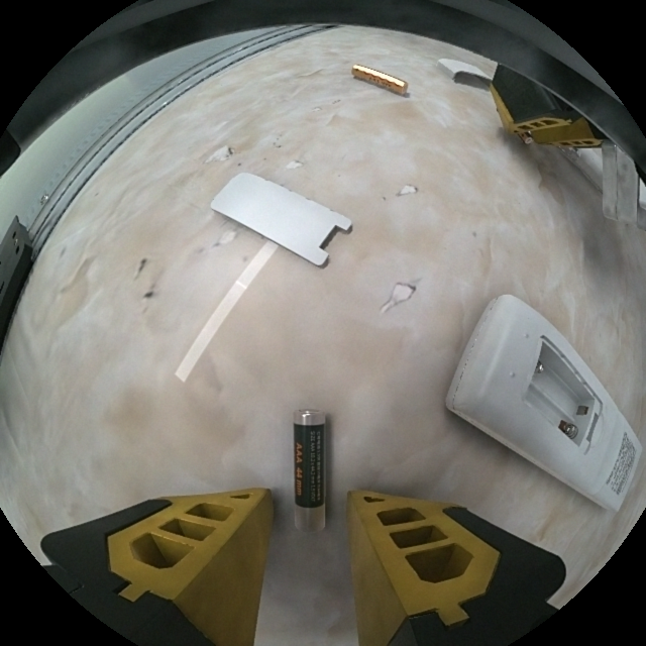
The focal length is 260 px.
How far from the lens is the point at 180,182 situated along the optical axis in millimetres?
104

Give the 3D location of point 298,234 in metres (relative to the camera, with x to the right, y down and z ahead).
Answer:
(-0.009, -0.034, 0.093)

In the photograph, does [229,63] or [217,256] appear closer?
[217,256]

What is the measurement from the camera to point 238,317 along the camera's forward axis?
0.09 metres

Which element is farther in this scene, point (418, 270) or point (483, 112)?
point (483, 112)

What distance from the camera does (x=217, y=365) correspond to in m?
0.09

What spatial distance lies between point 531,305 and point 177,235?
0.17 meters

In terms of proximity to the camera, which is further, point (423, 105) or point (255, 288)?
point (423, 105)

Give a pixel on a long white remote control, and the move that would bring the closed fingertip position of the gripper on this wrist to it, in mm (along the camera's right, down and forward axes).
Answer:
(508,347), offset (63, -54, -7)

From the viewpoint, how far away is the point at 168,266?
9.4 centimetres

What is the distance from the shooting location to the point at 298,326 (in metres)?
0.09

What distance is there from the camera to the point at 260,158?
4.18 inches

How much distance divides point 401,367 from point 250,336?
0.05m

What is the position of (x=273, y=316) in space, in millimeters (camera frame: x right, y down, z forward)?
(-18, -2, 90)

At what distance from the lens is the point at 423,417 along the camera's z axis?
0.269ft

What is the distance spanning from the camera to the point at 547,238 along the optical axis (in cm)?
9.9

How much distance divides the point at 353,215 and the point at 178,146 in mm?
119

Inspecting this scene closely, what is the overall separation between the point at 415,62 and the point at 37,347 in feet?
1.24

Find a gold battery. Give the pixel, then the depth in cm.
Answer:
(385, 82), 11.8 cm
